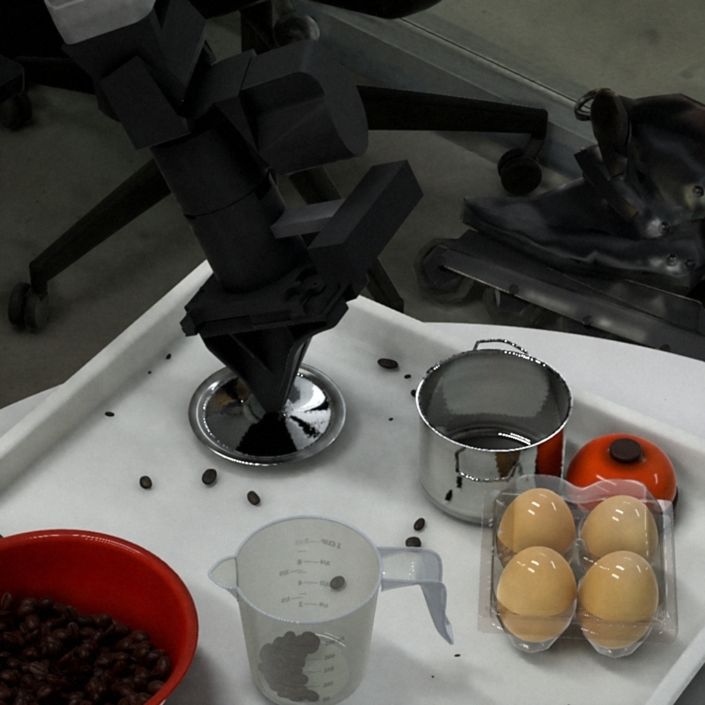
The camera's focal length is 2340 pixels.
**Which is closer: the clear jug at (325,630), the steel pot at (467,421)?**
the clear jug

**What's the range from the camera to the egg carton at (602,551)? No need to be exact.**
1.3 meters

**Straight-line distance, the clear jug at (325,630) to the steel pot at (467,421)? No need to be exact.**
0.3 meters

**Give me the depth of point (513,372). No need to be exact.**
1.5 meters

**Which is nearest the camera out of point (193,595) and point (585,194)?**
point (193,595)

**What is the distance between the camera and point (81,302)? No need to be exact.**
2.7 meters

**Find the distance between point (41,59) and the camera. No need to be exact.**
3.0 meters

